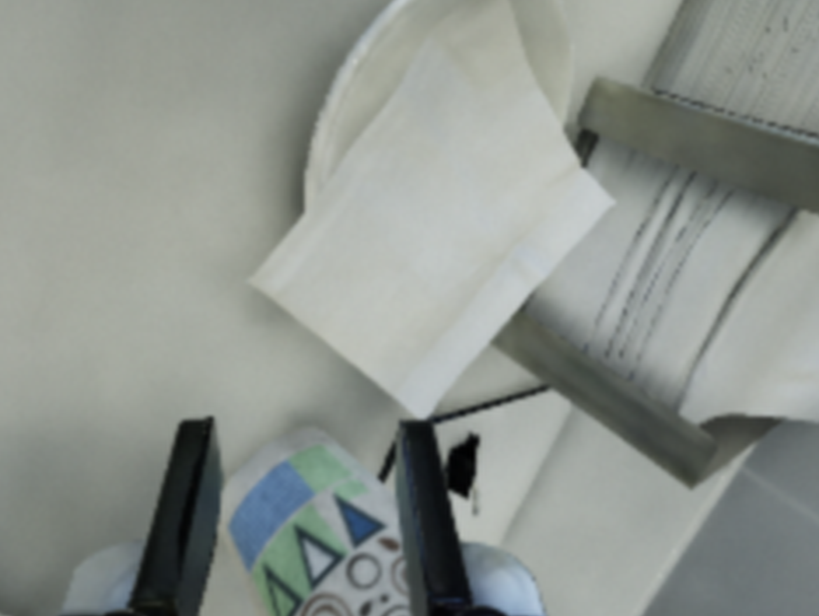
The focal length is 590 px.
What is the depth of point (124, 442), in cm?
19.3
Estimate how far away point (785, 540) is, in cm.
35.3
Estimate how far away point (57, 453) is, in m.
0.179
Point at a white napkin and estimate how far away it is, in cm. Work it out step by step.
Position in the image: (474, 134)
Edges: (336, 350), (542, 92)
Size in pixels = √((542 − 336)² + (350 − 92)²) = 330 px
True size ≈ 12.0 cm
Distance = focal length × true size ÷ size in pixels = 590 × 12.0 ÷ 330 = 21.5 cm
